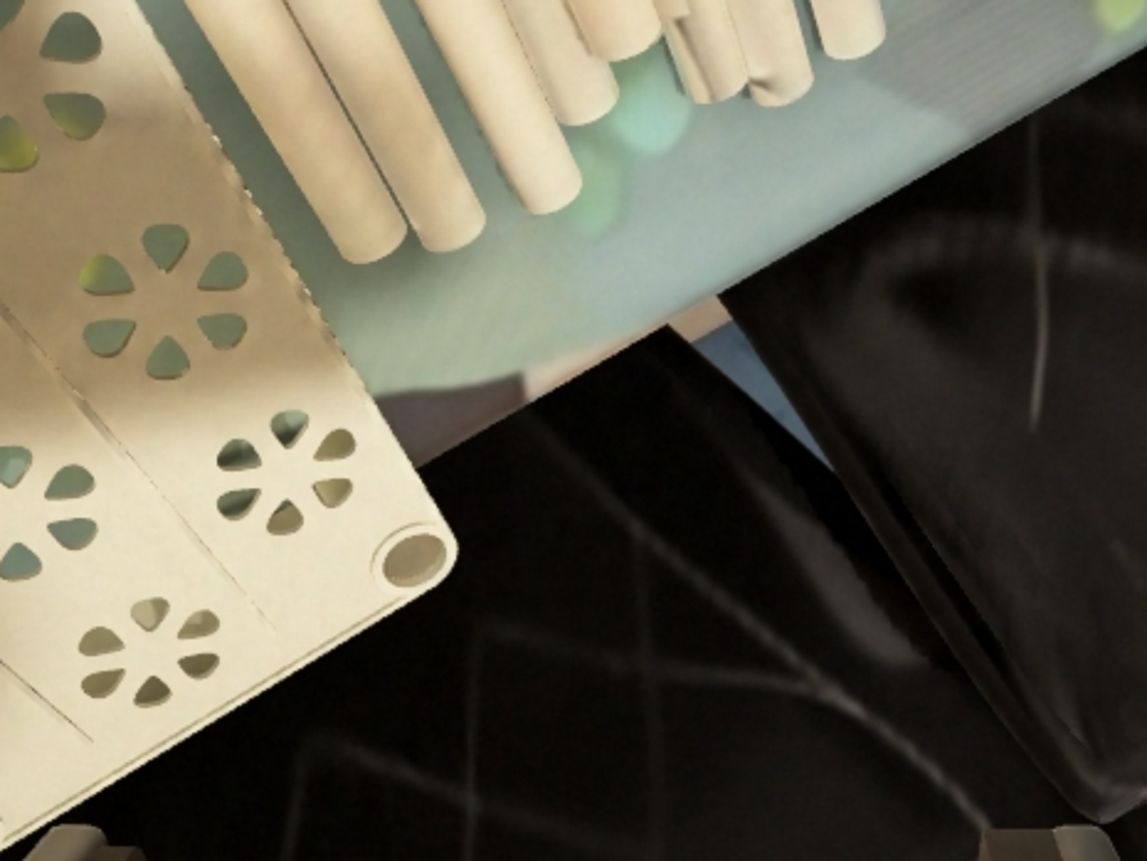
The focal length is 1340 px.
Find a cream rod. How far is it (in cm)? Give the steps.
Pixel: (477, 11)
Endpoints: (444, 56), (510, 23)
Apparent size = sqrt((510 - 444)^2 + (56 - 23)^2) = 74 px
Actual size ≈ 1.5 cm
Distance from the camera = focal length * actual size / apparent size = 1340 * 1.5 / 74 = 27.2 cm
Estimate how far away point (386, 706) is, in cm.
43.4
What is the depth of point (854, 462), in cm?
34.5
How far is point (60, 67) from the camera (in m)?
0.20
